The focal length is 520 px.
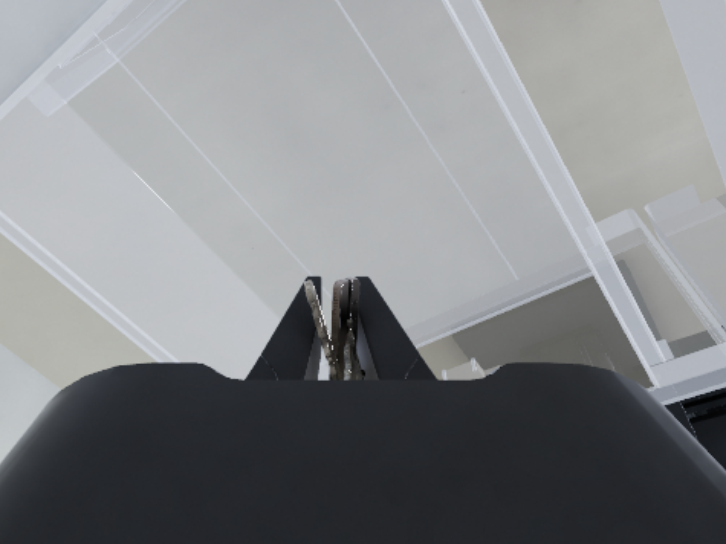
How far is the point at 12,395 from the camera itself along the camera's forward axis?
19.01 inches

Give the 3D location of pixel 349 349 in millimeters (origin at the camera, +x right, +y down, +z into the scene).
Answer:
(-4, 17, 120)

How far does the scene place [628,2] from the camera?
0.296 meters

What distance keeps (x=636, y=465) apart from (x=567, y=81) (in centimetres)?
34.0

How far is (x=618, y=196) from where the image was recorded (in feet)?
1.222

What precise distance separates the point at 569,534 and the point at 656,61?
36.1cm

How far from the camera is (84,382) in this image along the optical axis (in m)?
0.034

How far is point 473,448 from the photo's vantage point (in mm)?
29

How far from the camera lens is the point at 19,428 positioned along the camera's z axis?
1.564ft

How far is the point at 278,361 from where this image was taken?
0.113 m

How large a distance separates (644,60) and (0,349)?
0.580 m

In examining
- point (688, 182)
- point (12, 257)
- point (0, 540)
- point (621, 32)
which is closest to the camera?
point (0, 540)

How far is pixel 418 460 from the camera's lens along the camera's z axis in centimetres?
2.8

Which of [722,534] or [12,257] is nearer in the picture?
[722,534]

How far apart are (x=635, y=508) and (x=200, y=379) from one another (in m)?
0.024

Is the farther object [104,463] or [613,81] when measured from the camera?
[613,81]

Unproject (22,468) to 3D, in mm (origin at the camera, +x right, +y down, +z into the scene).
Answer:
(-18, 10, 27)

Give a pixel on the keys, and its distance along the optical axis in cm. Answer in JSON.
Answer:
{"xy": [343, 318], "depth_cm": 12.3}
